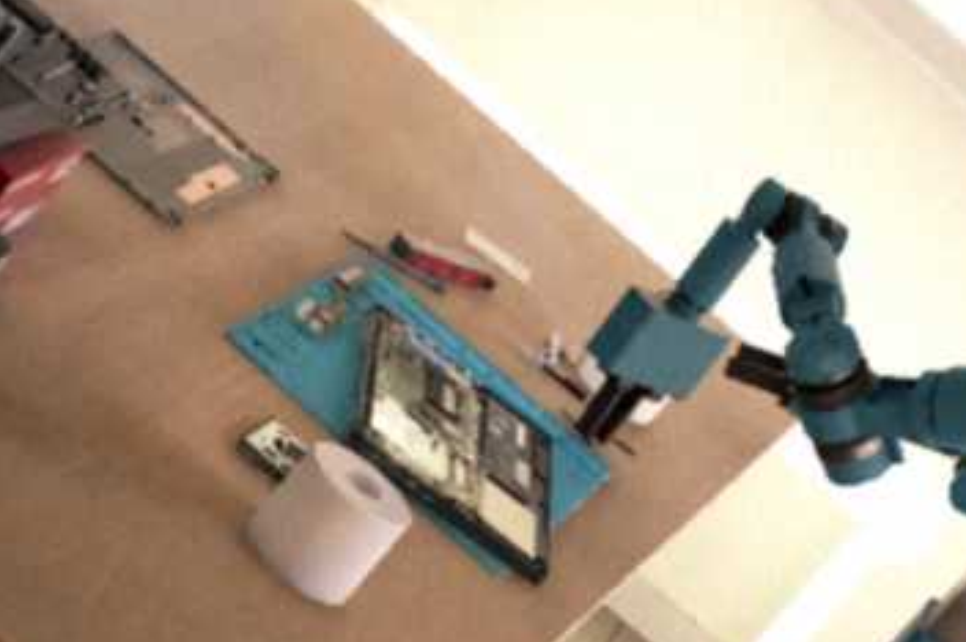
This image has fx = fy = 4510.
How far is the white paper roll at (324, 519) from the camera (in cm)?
389.2
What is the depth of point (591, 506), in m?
4.586
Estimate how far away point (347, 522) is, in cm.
386.4
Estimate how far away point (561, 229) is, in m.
5.289
